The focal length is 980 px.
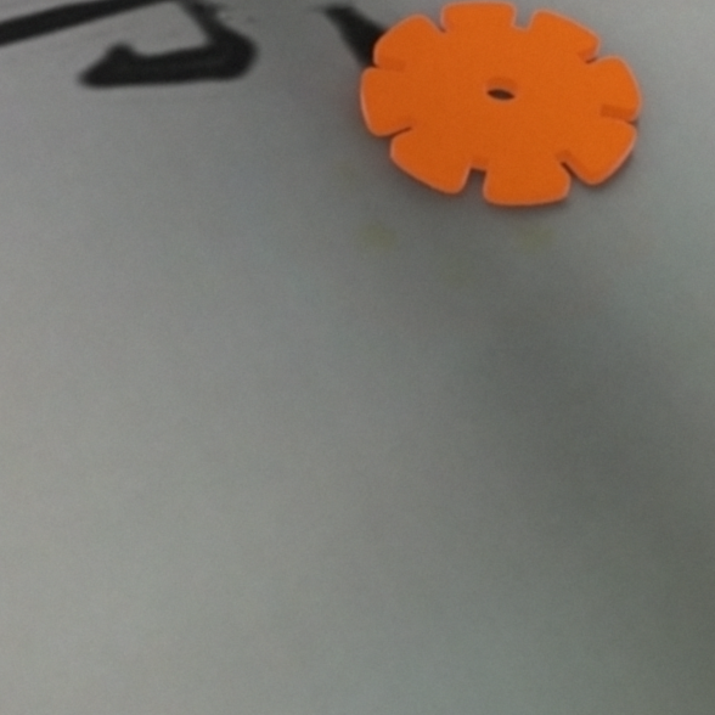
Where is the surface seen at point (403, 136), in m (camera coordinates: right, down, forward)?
(0.005, -0.025, 0.108)

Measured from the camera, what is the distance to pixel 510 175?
105mm

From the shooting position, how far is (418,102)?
0.111m

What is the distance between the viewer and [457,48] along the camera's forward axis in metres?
0.116

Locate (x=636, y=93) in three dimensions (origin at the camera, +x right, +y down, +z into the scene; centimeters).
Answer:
(3.3, -3.2, 11.3)

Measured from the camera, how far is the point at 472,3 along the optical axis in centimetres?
12.1

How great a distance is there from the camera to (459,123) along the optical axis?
0.359ft

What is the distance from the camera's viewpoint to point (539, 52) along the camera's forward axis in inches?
4.58

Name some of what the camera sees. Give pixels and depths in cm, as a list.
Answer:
- orange snowflake block [427, 88]: 11.2 cm

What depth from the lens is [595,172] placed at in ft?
0.348

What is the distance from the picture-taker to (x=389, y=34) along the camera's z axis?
0.385 feet
